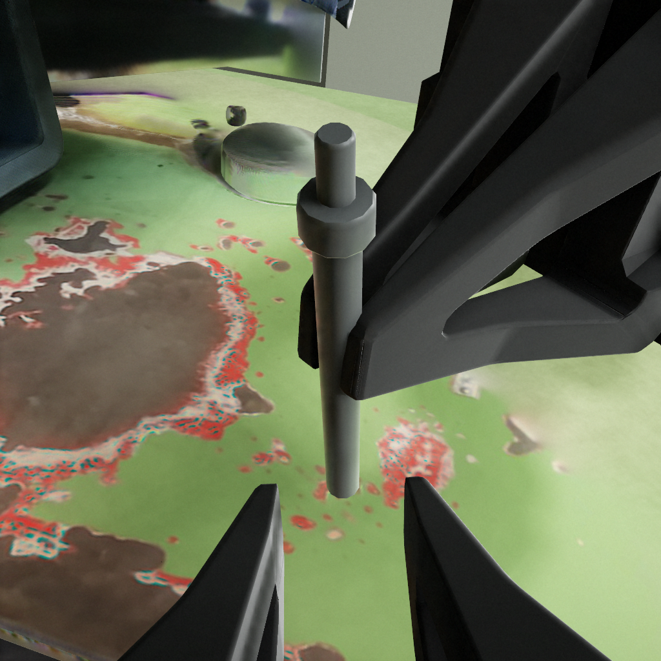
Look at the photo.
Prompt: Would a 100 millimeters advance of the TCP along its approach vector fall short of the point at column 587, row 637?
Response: no

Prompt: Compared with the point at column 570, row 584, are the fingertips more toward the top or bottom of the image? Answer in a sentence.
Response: The fingertips are nearer the top of the image than the point at column 570, row 584.

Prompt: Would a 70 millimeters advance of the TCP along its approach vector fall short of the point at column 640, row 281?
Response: no

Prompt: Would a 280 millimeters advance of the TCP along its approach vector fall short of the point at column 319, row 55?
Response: yes

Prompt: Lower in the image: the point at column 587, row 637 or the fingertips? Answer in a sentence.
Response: In the image, the point at column 587, row 637 appears lower than the fingertips.

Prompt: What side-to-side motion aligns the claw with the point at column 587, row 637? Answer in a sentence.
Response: The lateral move that lines the hand up with the point at column 587, row 637 is 7.6 centimeters right.

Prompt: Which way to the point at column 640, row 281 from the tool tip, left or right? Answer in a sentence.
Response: The side of the gripper that the point at column 640, row 281 is on is the right.

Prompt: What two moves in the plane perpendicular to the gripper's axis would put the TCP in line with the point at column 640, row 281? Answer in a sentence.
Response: It's 5.4 centimeters right and 2.4 centimeters up in the gripper's frame.

